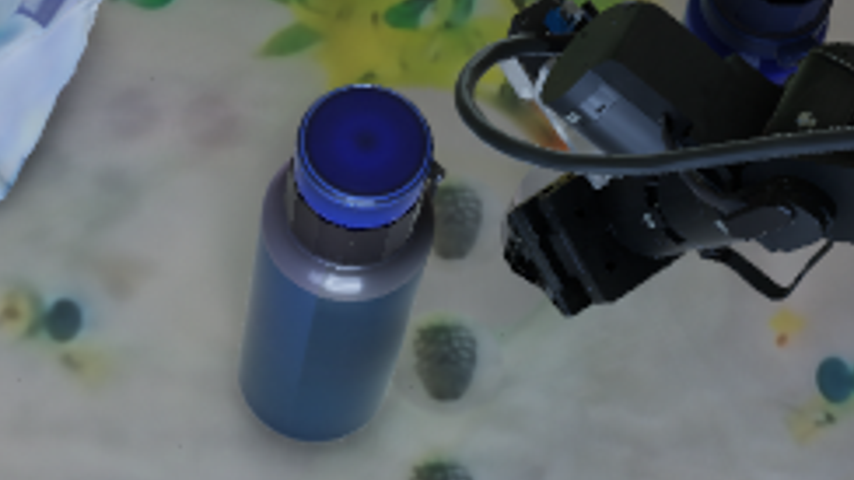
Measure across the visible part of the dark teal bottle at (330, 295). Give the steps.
Actual size ≈ 8.4 cm
Opposite edges: (248, 281), (412, 309)
Size in pixels = √((412 − 248)² + (309 − 281)²) = 166 px
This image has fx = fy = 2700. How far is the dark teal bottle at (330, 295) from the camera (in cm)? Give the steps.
Depth = focal length × actual size ÷ size in pixels = 2700 × 8.4 ÷ 166 = 136.6 cm
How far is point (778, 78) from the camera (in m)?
1.418
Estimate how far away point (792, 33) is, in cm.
138.9
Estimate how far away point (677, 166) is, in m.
1.159
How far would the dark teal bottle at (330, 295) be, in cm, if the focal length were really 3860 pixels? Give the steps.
Depth = focal length × actual size ÷ size in pixels = 3860 × 8.4 ÷ 166 = 195.3 cm
